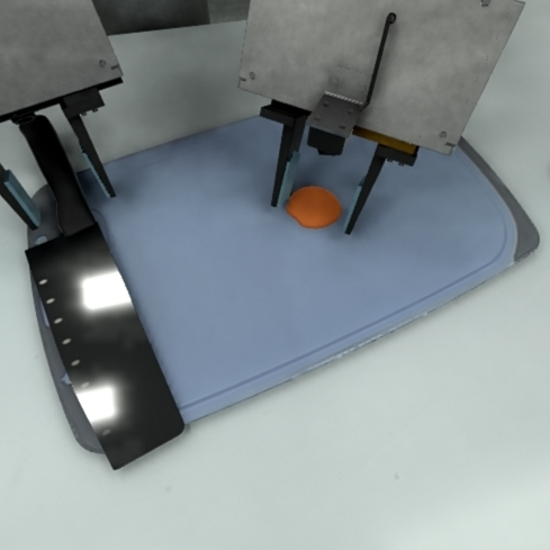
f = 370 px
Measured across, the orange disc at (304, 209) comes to 4.4 cm.
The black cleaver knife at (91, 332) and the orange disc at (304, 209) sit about 18.6 cm from each other.
